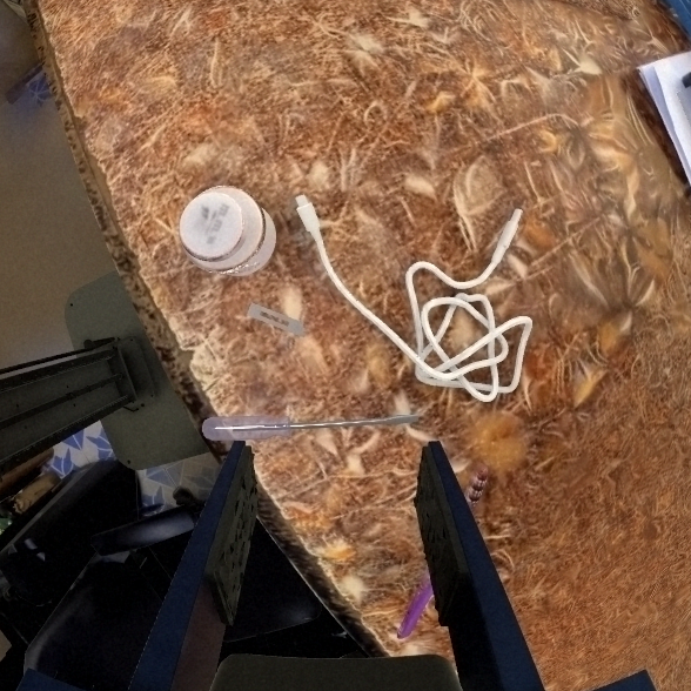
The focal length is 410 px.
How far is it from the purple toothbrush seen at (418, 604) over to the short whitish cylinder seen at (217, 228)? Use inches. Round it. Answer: Roughly 13 in.
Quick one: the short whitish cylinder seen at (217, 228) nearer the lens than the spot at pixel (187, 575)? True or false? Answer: false
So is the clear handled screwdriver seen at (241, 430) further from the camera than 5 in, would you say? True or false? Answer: true
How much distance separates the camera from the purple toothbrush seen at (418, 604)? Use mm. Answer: 296 mm.
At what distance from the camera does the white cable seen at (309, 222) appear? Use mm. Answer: It's 249 mm away.
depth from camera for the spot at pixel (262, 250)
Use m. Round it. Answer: 0.26 m.
